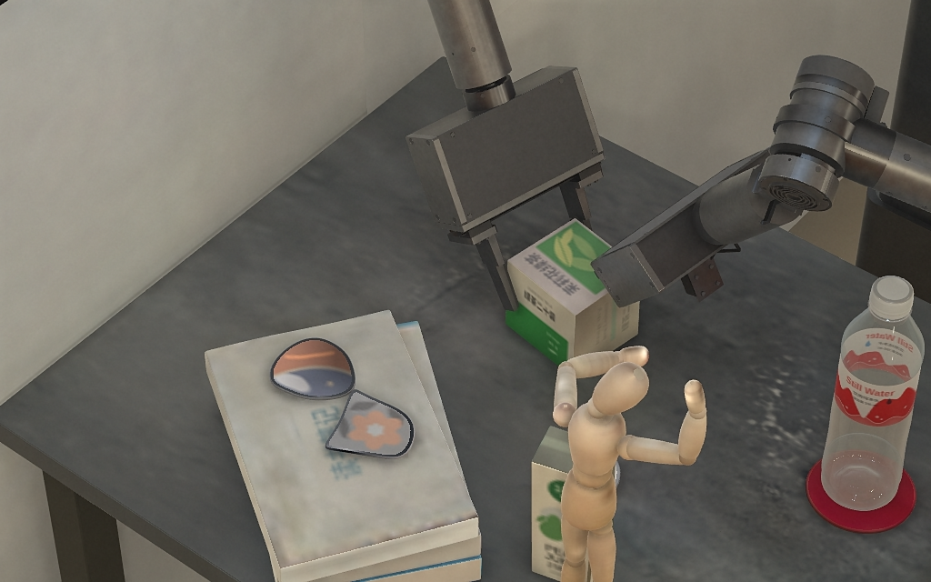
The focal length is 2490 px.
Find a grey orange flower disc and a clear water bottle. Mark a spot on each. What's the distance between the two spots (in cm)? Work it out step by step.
Grey orange flower disc: at (362, 434), depth: about 190.5 cm
Clear water bottle: at (855, 463), depth: about 192.1 cm
Difference across the image: about 38.0 cm
Depth difference = 192.1 - 190.5 = 1.6 cm
Straight-line distance = sqrt(difference across the image^2 + depth difference^2) = sqrt(38.0^2 + 1.6^2) = 38.0 cm
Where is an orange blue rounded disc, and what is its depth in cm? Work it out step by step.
Position in the image: (312, 357)
Edges: (270, 368), (353, 368)
Apparent span = 353 - 270 = 83 px
Actual span: about 6.5 cm
Distance from the camera = focal length * actual span / apparent span = 2490 * 6.5 / 83 = 195.0 cm
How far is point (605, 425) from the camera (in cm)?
166.0
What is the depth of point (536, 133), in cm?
205.2
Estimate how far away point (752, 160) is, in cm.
195.4
